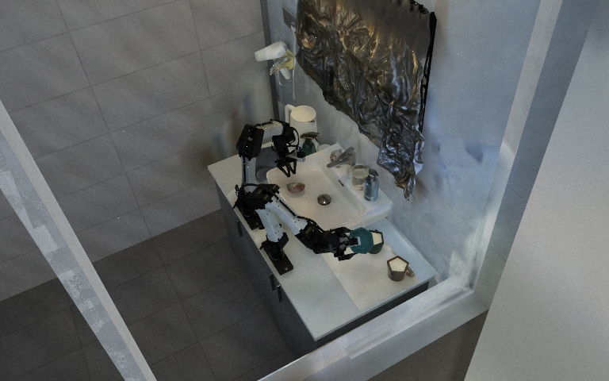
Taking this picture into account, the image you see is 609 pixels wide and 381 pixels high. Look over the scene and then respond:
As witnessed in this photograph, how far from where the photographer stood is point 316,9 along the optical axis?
7.677 ft

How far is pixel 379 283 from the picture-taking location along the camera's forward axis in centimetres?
236.0

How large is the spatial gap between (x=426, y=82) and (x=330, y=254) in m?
0.926

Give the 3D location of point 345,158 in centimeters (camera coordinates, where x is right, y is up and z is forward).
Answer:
(19.0, 15.0, 256.0)

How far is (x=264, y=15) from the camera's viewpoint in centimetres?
299.4

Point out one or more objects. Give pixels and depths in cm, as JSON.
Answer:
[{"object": "blue soap dispenser", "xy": [368, 189], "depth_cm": 247.8}]

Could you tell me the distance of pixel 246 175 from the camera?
8.173 ft

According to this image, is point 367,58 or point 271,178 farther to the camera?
point 271,178

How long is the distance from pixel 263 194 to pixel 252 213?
1.604 ft

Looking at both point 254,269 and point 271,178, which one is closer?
point 271,178

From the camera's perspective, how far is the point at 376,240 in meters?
2.439

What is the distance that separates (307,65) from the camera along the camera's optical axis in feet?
9.042

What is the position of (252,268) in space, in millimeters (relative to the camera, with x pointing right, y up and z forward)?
(-283, -426, 2997)

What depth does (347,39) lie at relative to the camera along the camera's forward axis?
2247 mm

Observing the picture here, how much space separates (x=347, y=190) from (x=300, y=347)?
0.785 metres

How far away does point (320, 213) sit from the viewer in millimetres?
2619

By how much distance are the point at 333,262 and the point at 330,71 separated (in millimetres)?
865
